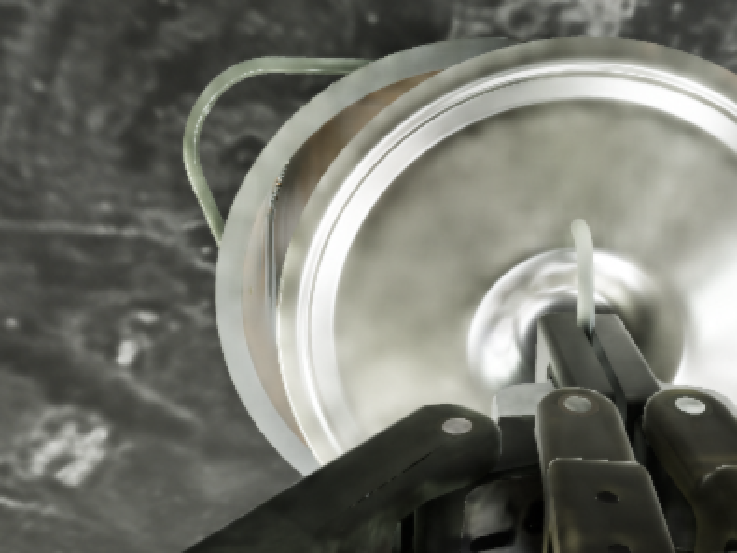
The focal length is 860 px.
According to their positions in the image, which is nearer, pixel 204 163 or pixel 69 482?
pixel 204 163

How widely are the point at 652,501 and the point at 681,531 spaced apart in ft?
0.120

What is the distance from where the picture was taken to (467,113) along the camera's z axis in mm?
165

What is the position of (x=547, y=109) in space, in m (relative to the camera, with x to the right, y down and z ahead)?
(0.035, -0.032, 0.165)

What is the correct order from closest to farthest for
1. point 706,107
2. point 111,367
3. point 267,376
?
1. point 706,107
2. point 267,376
3. point 111,367

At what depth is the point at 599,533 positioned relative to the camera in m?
0.089

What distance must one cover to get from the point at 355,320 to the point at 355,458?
0.070 meters

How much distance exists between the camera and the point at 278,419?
0.208m

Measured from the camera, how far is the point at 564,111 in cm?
16.5

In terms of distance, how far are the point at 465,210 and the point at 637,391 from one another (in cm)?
5.2

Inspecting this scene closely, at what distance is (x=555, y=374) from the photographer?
0.146m

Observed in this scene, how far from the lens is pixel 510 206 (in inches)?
6.57

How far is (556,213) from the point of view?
6.52 inches

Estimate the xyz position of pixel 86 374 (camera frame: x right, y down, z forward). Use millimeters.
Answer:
(-86, 30, 267)

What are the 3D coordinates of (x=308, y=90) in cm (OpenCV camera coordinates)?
(-1.6, -5.1, 23.6)

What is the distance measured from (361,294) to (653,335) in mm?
60

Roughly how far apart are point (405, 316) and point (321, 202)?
0.029m

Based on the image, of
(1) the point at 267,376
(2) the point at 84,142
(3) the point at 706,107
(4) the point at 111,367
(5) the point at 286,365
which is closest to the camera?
(3) the point at 706,107

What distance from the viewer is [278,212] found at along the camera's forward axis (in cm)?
24.4

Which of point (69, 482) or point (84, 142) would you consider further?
point (69, 482)

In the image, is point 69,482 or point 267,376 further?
point 69,482

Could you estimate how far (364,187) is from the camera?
6.69 inches

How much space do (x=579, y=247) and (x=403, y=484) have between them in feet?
0.227
